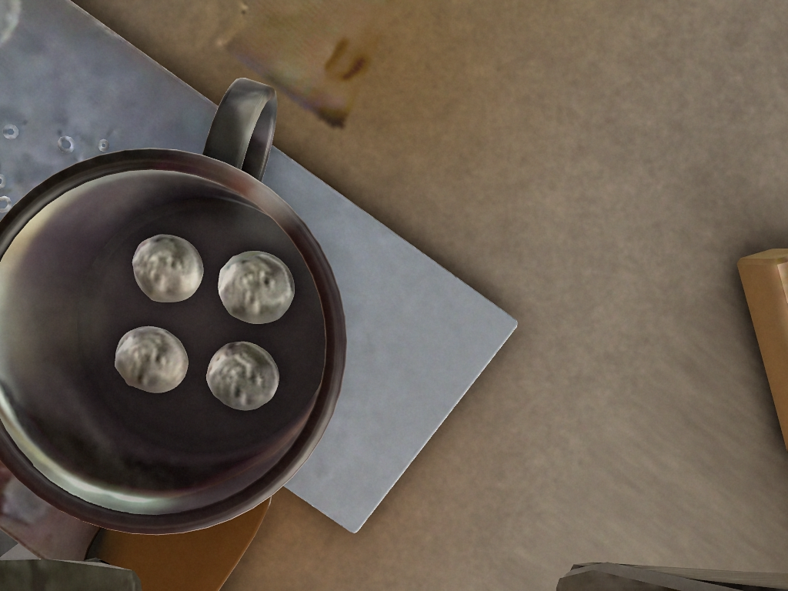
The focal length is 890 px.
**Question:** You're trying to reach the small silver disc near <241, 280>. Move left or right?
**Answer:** left

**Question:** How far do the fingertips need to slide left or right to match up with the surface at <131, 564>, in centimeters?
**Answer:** left by 6.9 cm

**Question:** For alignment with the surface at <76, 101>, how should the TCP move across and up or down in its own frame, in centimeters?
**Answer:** left by 8.2 cm / up by 1.2 cm

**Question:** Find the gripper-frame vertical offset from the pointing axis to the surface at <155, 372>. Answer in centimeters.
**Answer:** down by 5.0 cm

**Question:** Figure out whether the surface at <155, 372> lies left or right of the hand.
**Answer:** left

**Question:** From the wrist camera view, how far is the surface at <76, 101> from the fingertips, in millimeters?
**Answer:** 186 mm

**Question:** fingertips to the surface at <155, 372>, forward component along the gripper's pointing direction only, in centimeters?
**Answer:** 12.5 cm

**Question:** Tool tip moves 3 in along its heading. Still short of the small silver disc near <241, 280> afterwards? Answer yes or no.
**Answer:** yes

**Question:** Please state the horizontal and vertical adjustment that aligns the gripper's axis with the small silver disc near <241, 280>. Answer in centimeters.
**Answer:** left by 3.5 cm / down by 2.8 cm

